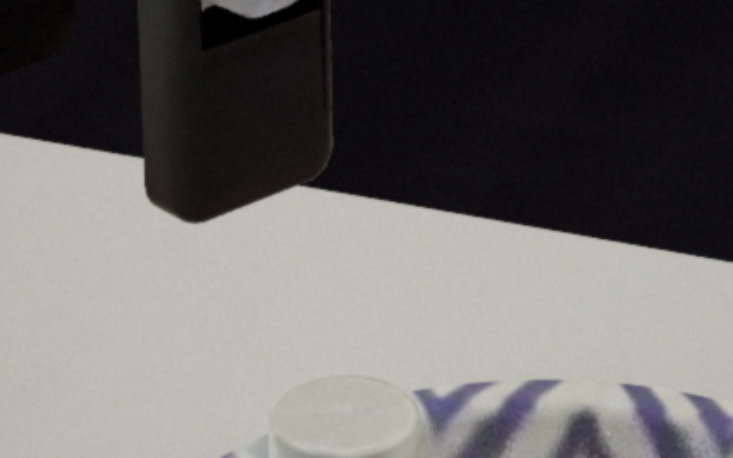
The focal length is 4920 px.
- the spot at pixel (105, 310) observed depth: 37.6 in
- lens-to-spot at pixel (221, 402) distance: 36.5 in
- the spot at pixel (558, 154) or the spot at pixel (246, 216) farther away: the spot at pixel (558, 154)
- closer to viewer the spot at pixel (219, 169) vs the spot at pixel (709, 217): the spot at pixel (219, 169)
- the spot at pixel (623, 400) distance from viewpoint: 33.6 in
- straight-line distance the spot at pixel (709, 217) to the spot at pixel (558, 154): 3.9 in
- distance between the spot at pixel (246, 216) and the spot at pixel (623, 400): 6.0 in
